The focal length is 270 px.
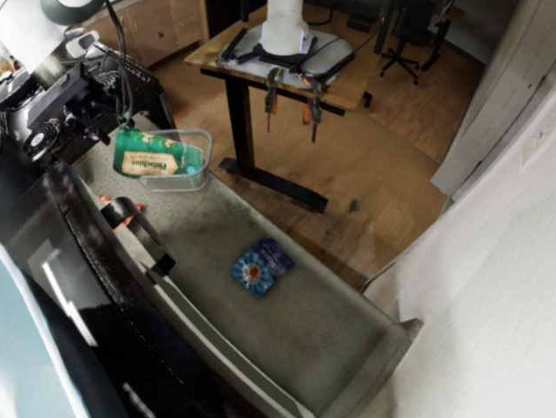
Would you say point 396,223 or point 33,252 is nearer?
point 33,252

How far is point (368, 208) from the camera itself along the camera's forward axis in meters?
1.586

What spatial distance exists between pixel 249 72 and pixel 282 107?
1174 millimetres

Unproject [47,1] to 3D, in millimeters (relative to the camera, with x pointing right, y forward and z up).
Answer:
(-285, 182, 257)

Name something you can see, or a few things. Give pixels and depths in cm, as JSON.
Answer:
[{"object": "blue packet", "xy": [263, 256], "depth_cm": 49.4}, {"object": "clear plastic lunchbox", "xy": [198, 138], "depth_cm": 58.2}]

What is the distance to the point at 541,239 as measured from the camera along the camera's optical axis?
19.4cm

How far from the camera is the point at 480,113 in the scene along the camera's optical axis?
112.9cm

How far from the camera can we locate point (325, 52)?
3.064 feet

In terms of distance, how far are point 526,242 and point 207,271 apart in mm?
509

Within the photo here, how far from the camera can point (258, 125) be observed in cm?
187.6

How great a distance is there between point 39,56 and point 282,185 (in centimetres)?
127.9

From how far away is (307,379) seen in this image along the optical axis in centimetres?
41.2

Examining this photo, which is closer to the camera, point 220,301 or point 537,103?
point 220,301

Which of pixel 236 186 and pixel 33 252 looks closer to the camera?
pixel 33 252

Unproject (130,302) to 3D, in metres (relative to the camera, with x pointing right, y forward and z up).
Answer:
(-0.127, 0.204, -0.080)

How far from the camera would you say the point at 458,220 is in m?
0.561

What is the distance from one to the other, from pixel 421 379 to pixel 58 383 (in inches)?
15.02

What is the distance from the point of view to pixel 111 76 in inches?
28.08
